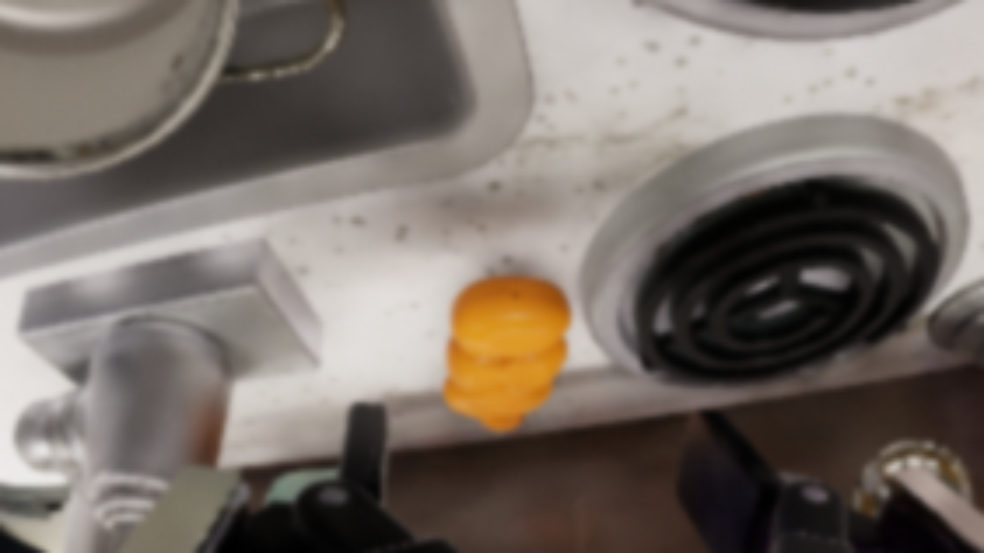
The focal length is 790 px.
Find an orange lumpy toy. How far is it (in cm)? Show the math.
Position in the image: (502, 386)
Endpoints: (444, 353), (567, 353)
Apparent size = 567 - 444 = 123 px
Physical size: about 3.9 cm
Distance = focal length * physical size / apparent size = 790 * 3.9 / 123 = 25.0 cm
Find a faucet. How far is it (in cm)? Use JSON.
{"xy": [232, 309], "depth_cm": 22.8}
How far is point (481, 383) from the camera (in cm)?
25.4
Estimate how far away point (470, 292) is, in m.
0.23
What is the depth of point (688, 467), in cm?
16.1
